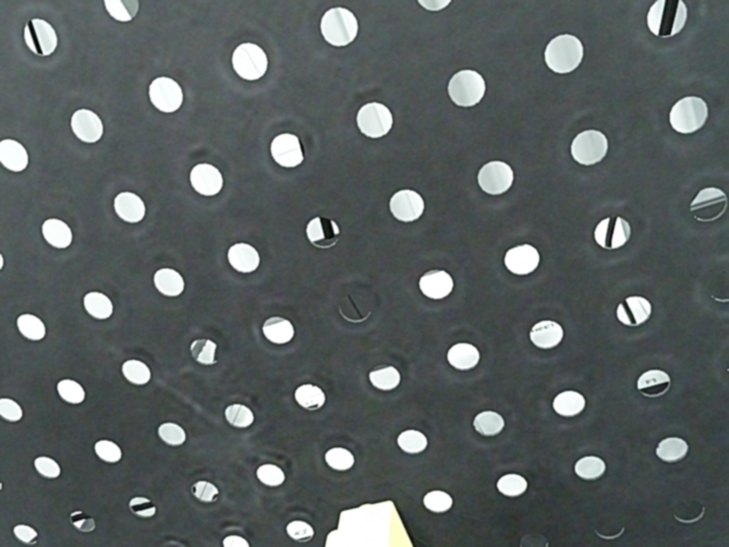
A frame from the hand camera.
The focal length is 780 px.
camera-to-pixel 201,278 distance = 14.6 centimeters.
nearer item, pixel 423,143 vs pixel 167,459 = Pixel 423,143.
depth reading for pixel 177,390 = 15.8 centimeters.
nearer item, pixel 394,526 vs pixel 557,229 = Pixel 557,229.
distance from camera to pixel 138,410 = 16.2 centimeters.
